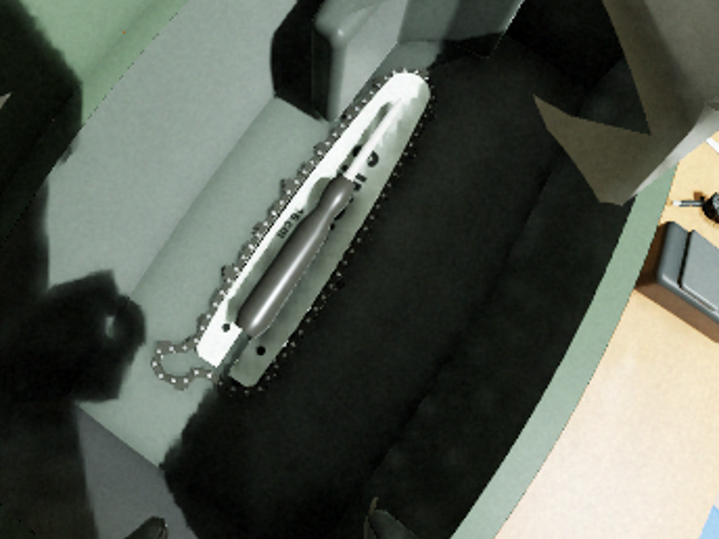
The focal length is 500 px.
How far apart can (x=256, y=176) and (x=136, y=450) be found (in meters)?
0.15

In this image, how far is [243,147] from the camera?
24.7 cm

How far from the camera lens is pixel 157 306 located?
0.746 feet

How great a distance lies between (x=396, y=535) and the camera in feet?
0.25

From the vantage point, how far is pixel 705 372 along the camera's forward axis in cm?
26.2

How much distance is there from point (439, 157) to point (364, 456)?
0.509 feet

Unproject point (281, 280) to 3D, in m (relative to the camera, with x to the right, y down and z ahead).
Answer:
(-0.034, 0.005, 0.217)

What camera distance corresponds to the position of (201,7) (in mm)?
144

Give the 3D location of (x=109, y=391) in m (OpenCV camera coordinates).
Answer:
(-0.122, 0.059, 0.217)

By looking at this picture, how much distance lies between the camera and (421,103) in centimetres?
25.7

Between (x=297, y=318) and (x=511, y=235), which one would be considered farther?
(x=511, y=235)

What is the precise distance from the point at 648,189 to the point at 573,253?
36mm

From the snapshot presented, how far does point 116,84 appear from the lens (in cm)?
12.8

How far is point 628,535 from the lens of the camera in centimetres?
23.9

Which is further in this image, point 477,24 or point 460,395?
point 477,24

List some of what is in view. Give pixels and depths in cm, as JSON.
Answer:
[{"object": "black charger", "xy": [717, 289], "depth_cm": 23.2}, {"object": "screwdriver", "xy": [264, 301], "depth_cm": 21.4}, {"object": "battery pack", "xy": [414, 17], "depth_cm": 24.1}, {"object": "saw chain", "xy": [360, 105], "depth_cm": 25.5}]

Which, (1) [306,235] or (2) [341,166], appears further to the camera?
(2) [341,166]

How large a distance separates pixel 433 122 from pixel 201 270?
14.4 centimetres
